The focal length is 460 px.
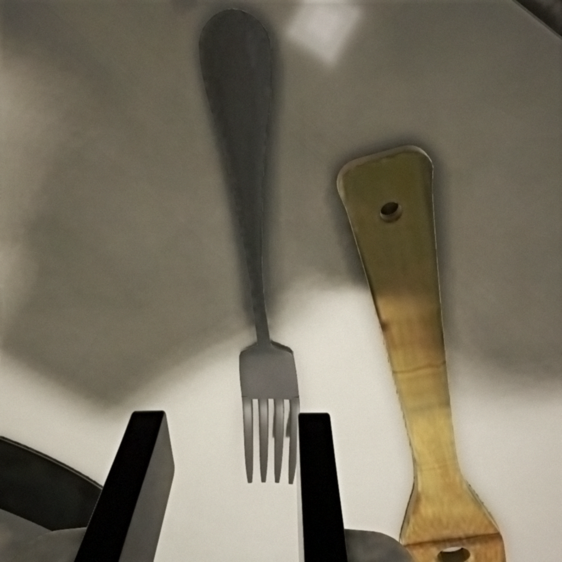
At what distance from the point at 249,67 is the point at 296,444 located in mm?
160

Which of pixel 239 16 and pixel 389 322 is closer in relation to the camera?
pixel 239 16

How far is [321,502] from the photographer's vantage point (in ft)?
0.28

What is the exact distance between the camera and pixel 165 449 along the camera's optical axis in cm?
10.4

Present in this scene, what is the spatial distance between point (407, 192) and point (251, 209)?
54 millimetres

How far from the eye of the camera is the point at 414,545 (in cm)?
27.3

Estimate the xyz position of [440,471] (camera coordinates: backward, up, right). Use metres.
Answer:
(-0.236, -0.097, 0.081)

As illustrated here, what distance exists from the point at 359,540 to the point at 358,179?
0.11 m

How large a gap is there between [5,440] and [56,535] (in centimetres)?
19.2

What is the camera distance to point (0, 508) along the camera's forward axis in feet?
0.70

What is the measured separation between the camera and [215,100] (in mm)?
147

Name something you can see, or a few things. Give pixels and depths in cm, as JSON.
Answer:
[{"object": "metal fork", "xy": [270, 371], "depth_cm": 20.8}, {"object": "wooden utensil", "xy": [385, 251], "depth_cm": 16.9}]

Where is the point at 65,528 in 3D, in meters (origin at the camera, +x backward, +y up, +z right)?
(-0.228, -0.122, -0.106)

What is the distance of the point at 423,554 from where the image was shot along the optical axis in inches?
10.93

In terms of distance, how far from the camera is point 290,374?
20.8cm

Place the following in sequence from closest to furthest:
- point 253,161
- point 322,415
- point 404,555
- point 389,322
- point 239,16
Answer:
point 404,555
point 322,415
point 239,16
point 253,161
point 389,322

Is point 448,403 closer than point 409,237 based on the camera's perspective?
No

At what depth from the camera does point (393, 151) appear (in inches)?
6.03
